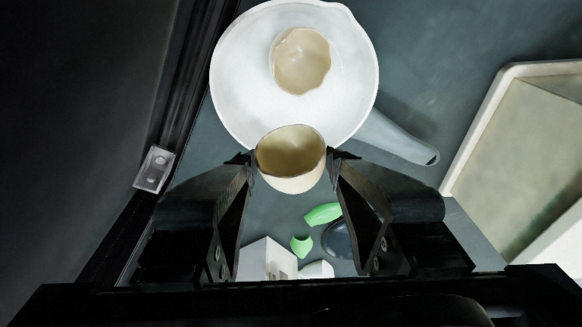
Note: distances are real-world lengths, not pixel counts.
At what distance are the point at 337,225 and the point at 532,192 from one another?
0.187 metres

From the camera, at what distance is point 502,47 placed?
177mm

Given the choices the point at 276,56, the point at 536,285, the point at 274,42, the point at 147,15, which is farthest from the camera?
the point at 276,56

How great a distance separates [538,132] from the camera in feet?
0.542

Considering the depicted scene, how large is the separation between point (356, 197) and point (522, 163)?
0.521 ft

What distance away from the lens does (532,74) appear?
7.12 inches

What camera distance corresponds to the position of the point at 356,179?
0.101m

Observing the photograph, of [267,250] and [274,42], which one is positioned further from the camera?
[267,250]

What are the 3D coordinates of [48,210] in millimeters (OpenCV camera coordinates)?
(-90, 18, 83)

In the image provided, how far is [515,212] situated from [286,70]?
0.720 ft

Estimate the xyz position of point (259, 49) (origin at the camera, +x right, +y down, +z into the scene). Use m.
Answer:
(-0.023, -0.084, 0.165)

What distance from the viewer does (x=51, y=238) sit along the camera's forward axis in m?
0.094

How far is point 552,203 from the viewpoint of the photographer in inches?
6.27

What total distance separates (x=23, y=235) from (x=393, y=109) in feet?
0.777

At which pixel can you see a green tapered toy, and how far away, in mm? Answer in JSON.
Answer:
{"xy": [334, 212], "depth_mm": 278}

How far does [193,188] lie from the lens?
0.273 ft

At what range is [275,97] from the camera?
190 millimetres

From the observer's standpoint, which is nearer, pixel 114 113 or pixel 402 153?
pixel 114 113
